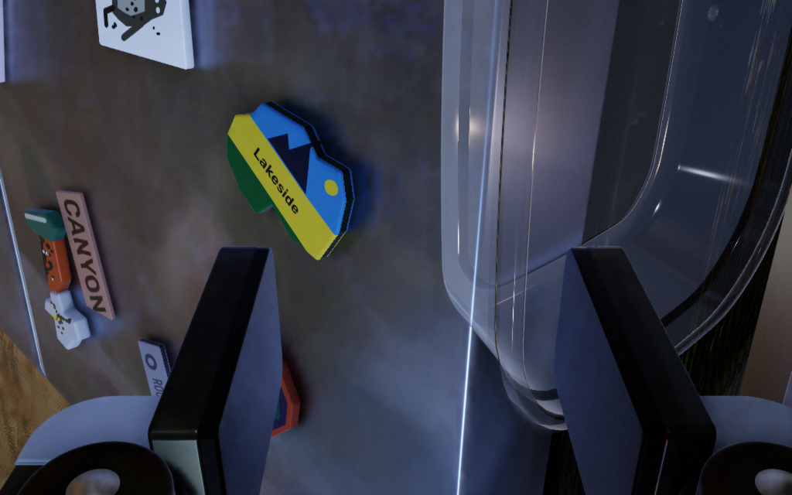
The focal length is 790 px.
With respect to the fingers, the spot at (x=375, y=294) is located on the left.
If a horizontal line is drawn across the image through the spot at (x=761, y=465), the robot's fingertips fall above it.
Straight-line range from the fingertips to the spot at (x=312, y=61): 0.200 m.
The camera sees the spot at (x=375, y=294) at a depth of 0.304 m.
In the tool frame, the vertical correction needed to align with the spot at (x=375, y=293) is 0.104 m down.
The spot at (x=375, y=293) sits 0.196 m from the gripper's fingertips.
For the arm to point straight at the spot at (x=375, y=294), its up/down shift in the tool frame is 0.104 m down.
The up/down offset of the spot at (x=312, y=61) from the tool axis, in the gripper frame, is 0.022 m down.
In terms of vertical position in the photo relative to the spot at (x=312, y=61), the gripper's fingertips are further down.
